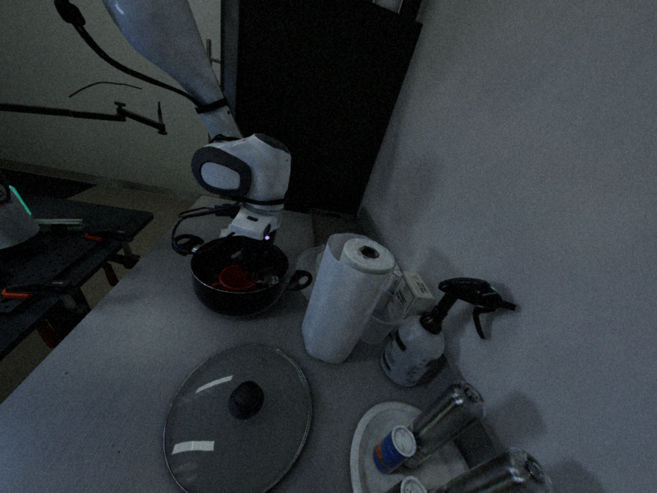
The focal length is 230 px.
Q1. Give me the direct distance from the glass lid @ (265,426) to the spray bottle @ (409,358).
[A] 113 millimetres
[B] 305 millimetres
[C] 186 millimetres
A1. [B] 305 millimetres

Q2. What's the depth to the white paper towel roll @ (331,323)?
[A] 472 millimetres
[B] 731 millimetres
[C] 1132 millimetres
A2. [A] 472 millimetres

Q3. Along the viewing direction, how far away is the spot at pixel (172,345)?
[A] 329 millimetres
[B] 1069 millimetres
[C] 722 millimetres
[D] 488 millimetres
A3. [D] 488 millimetres

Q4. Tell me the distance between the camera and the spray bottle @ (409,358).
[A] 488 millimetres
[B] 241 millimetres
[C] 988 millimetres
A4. [A] 488 millimetres

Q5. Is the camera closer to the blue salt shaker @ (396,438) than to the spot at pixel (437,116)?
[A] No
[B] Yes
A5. [B] Yes

